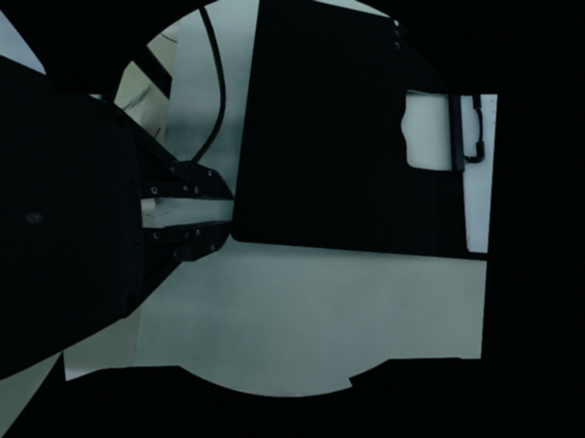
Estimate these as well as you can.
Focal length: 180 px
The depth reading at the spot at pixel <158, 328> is 21.3 cm.
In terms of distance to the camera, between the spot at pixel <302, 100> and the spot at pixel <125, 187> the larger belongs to the spot at pixel <302, 100>.
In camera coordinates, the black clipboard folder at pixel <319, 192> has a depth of 20.2 cm.
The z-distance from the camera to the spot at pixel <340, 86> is 22.3 cm.
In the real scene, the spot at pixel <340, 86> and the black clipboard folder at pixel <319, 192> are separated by 14.2 cm, point to point.
